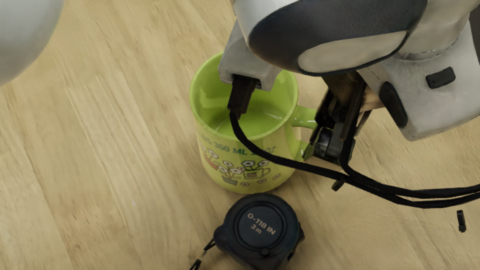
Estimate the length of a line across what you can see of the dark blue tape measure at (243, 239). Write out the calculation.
Real size: about 6.1 cm
Edges: (221, 224), (284, 267)
Size in the image = sqrt((284 - 221)^2 + (267 - 224)^2) = 76 px
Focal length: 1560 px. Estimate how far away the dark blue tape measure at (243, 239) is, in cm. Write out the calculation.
Depth = focal length * real size / size in the image = 1560 * 6.1 / 76 = 125.2 cm
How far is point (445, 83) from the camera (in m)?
1.04
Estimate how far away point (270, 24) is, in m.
0.92
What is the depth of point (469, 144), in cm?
129.4
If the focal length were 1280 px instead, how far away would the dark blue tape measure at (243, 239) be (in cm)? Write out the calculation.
Depth = focal length * real size / size in the image = 1280 * 6.1 / 76 = 102.7 cm
